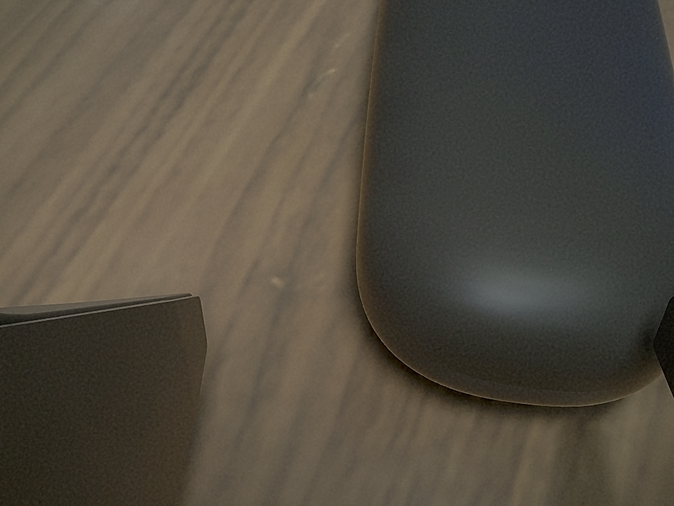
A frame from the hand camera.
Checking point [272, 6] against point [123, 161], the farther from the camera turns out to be point [272, 6].
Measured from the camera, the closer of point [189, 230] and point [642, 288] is point [642, 288].
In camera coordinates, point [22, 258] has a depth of 172 mm.
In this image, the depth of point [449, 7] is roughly 170 mm.
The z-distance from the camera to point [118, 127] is 196 mm.
